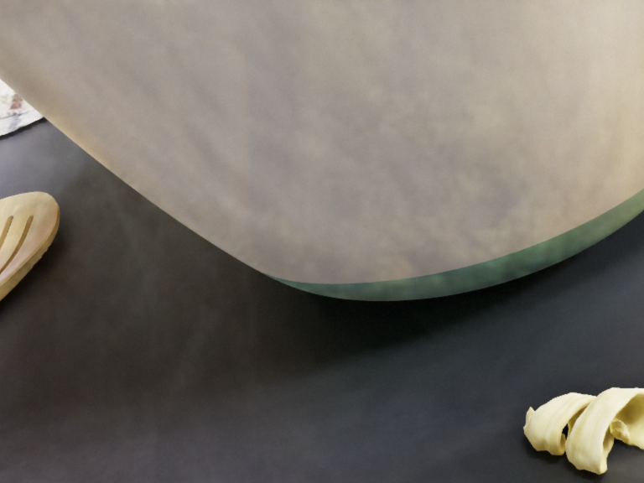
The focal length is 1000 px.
[INFO] the spot at pixel (130,111) camera range: 23.4 centimetres.
[INFO] the spot at pixel (92,10) camera range: 20.7 centimetres.
[INFO] the spot at pixel (620,449) camera range: 24.3 centimetres.
[INFO] the spot at pixel (144,213) camera range: 44.5 centimetres.
[INFO] the spot at pixel (363,159) camera range: 23.5 centimetres.
[INFO] the spot at pixel (388,123) camera range: 22.6 centimetres.
[INFO] camera depth of the spot at pixel (383,91): 21.8 centimetres.
[INFO] est. distance the spot at pixel (363,159) to the spot at pixel (383,91): 2.2 centimetres.
